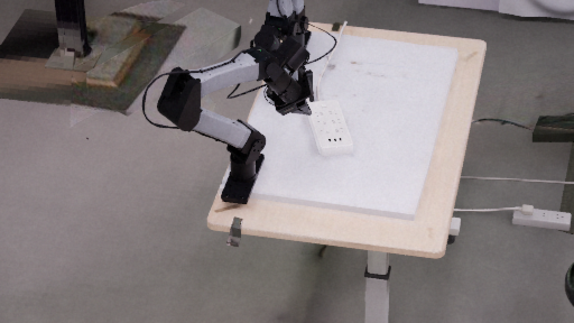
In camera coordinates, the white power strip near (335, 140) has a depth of 4.07 m.
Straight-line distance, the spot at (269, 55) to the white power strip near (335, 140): 0.39 m.
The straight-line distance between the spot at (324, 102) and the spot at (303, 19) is 0.28 m.
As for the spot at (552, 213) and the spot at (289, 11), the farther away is the spot at (552, 213).
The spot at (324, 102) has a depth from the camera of 4.21 m.
